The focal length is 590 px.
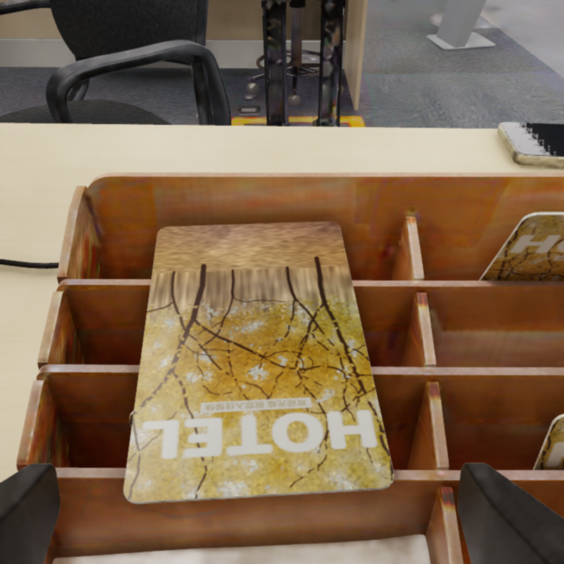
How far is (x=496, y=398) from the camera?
0.504ft

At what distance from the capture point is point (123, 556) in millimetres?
150

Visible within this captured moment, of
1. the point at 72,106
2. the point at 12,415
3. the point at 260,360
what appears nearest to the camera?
the point at 260,360

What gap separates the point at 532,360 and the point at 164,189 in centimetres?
12.2

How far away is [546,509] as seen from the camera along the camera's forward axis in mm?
91

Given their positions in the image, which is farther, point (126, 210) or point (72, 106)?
point (72, 106)

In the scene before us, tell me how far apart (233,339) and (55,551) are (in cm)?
7.4

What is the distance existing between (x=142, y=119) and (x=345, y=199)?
114.7 cm

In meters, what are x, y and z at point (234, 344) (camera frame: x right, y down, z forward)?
(-0.011, 0.015, 0.144)

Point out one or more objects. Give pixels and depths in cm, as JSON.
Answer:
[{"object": "black smartphone", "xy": [524, 147], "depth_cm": 48.4}, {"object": "card", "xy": [235, 341], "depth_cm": 14.4}]

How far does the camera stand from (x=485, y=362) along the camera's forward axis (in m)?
0.180

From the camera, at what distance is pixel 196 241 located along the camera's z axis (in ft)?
0.563

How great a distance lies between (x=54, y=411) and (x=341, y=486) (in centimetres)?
8.1

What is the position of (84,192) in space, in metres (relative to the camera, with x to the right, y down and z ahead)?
(-0.059, -0.027, 0.177)

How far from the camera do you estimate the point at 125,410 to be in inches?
6.16

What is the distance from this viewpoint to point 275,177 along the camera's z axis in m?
0.173

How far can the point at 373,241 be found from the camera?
18.8cm

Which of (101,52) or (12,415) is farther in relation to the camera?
(101,52)
